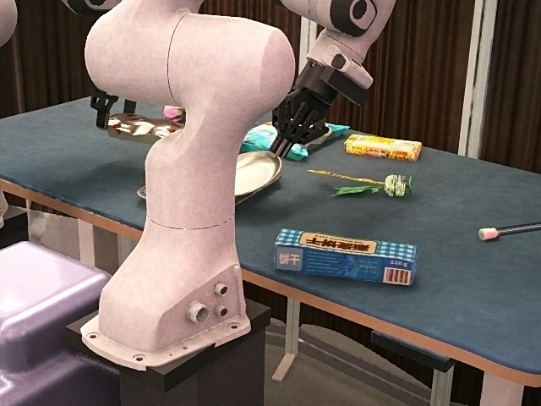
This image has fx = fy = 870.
Question: How much further away from here is the yellow snack packet @ (363, 143) than the spot at pixel (84, 309)?
A: 63cm B: 38cm
Answer: A: 63cm

Question: Depth to the blue biscuit box @ (354, 257), please.
A: 126cm B: 57cm C: 85cm
Answer: A: 126cm

Question: So how far away from us is the spot at pixel (263, 236) in this picture?
A: 141cm B: 226cm
Answer: A: 141cm

Question: Could you estimate how far the spot at pixel (8, 36) is from the camera?
A: 128cm B: 317cm C: 201cm D: 81cm
Answer: A: 128cm

Question: The spot at pixel (105, 201) — depth?
A: 104cm B: 153cm C: 70cm
Answer: B: 153cm

